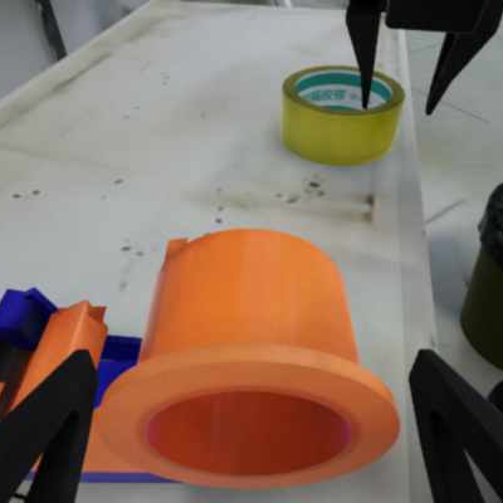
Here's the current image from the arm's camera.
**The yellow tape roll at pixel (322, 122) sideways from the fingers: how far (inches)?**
2.0 in to the right

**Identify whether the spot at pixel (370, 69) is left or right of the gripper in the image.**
right

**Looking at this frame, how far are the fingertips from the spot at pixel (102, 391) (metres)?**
0.105 m

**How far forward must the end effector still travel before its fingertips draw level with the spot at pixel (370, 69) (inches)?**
9.4 in

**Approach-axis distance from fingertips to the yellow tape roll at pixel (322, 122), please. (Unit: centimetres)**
22.7 cm

